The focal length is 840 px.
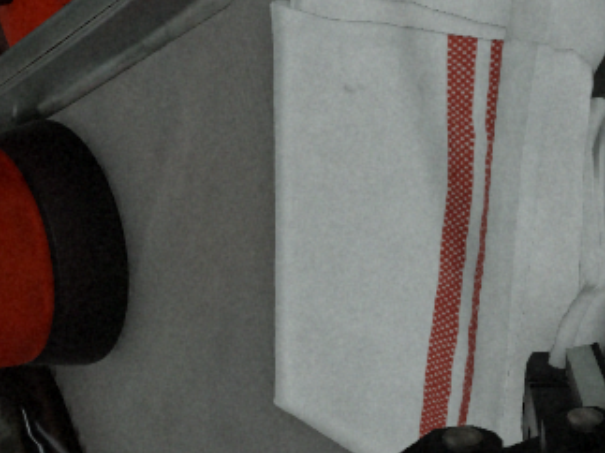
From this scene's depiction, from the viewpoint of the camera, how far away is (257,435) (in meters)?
0.337

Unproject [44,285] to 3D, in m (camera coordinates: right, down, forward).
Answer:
(-0.105, 0.025, 0.374)

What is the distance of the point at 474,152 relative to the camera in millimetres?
227

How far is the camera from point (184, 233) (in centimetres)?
35.3

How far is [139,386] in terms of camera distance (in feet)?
1.317

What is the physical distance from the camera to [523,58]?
0.185 m

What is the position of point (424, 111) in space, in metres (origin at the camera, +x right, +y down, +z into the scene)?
(0.035, -0.033, 0.239)

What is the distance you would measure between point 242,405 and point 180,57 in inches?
5.39

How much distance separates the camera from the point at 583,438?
4.45 inches

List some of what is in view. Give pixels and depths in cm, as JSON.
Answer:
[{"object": "snack bag", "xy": [19, 409], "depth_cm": 45.2}, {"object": "white towel", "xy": [418, 251], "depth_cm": 24.9}]

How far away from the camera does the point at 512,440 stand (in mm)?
189

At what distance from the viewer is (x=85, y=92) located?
0.393 m
